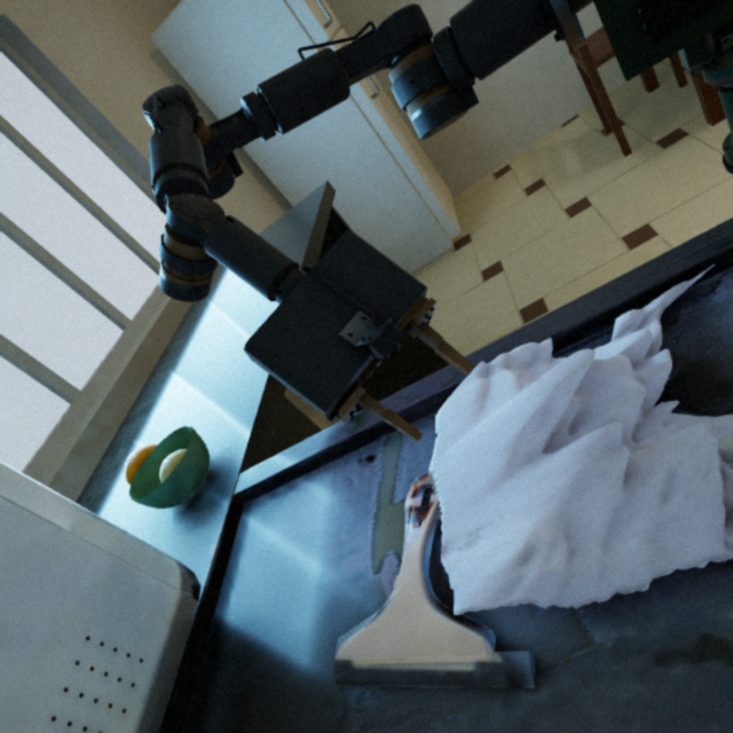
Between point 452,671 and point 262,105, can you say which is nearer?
point 452,671

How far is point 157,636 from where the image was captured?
504 mm

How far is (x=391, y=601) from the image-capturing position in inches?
16.91

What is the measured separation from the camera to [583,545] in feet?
1.119

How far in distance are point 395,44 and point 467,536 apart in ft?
2.252

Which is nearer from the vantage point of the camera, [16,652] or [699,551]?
[699,551]

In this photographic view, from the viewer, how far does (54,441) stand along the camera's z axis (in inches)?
47.33

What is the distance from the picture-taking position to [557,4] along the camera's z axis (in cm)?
61.7

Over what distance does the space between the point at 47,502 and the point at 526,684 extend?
1.426ft

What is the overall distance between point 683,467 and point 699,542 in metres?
0.044

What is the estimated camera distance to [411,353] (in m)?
2.053

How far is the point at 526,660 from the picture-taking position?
341mm

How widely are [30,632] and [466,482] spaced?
37.9cm

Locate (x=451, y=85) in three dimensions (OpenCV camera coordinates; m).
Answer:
(0.126, -0.415, 0.757)

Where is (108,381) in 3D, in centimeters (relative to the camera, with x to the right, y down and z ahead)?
(-70.5, 4.2, 140.2)

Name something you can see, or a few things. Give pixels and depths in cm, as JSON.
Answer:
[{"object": "squeegee", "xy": [426, 652], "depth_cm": 38.3}, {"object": "white cloth", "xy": [564, 467], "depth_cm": 35.9}]

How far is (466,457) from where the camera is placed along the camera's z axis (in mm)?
439

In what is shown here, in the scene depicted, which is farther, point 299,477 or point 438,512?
point 299,477
